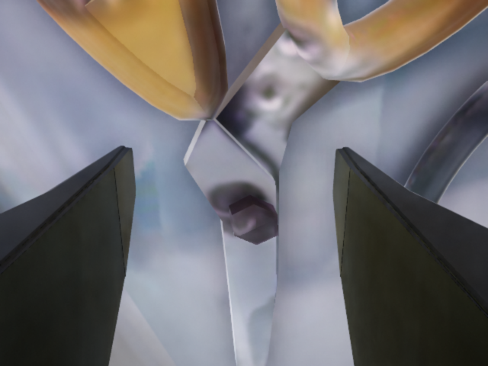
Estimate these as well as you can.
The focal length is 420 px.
(1) the 3d offset from hand to point (x=35, y=121) in hand frame
Solution: left: 4.7cm, up: 1.8cm, forward: 0.6cm
(2) What is the two-direction offset between the gripper axis and point (x=321, y=336)?
Solution: right: 2.7cm, down: 5.6cm
(3) How far would the fingers have to move in a straight line to touch point (x=229, y=335)?
Solution: approx. 5.8cm
(4) How far is point (x=321, y=336) beyond where the jaws currently end, along the gripper axis?
Solution: approx. 1.8cm
